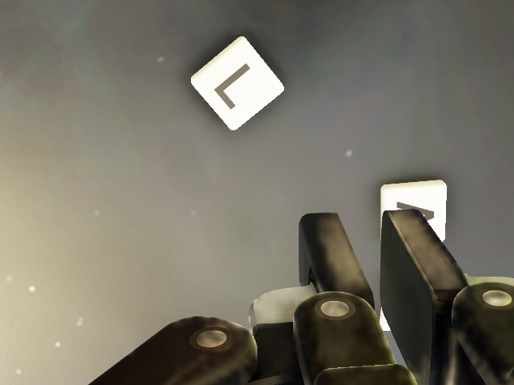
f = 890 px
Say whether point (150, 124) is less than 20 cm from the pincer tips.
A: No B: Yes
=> B
